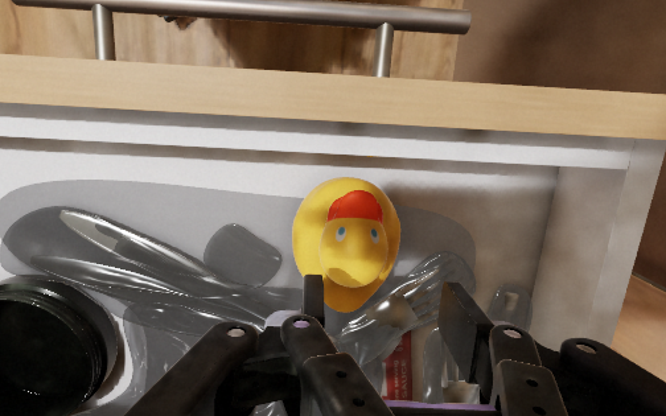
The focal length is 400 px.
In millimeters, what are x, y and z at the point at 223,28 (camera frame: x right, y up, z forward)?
(-245, 402, 881)

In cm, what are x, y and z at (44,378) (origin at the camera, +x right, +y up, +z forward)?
(-19.9, -11.7, 26.4)

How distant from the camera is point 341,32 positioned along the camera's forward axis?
35.40 inches

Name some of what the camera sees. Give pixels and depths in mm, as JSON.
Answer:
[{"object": "black bowl", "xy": [12, 366], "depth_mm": 261}, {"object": "yellow duck toy", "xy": [334, 237], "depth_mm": 188}]

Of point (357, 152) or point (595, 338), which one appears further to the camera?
point (595, 338)

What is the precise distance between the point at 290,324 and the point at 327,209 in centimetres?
10.4

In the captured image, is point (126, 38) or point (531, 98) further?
point (126, 38)

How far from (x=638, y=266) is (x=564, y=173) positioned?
19.1 cm

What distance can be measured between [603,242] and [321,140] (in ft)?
0.517

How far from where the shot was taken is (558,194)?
252 millimetres

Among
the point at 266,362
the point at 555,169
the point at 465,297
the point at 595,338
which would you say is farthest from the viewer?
the point at 555,169

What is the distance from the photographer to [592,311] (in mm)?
219

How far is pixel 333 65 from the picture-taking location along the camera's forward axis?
0.916m

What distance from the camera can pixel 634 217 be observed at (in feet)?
0.677

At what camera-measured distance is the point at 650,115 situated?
0.163m

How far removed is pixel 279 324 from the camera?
0.125 m

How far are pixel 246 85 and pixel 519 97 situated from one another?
0.107m

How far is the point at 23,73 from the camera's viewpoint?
145 millimetres
